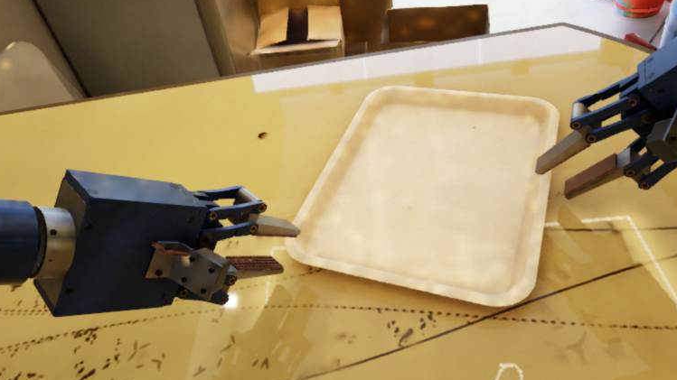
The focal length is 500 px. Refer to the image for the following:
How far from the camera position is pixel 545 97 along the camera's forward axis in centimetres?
62.2

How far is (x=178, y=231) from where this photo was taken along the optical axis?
33.3 cm

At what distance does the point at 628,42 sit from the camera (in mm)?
687

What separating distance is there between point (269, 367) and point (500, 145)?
34.8 centimetres

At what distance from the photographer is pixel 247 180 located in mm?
582

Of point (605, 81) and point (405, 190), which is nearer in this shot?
point (405, 190)

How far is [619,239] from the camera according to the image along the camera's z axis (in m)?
0.45

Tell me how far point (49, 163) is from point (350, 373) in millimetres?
512

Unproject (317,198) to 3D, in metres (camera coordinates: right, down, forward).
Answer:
(-0.022, 0.009, 0.520)

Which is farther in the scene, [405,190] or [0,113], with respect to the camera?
[0,113]

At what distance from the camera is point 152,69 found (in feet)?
5.21

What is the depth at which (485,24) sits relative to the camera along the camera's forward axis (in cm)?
197.4

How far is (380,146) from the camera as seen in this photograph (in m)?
0.59

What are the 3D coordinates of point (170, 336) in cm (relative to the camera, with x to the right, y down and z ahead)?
(-14.9, 13.0, 43.6)

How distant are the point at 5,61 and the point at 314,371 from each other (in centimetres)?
136.1

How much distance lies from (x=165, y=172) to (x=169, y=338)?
0.796ft

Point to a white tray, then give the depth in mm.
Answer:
(476, 207), 499 mm
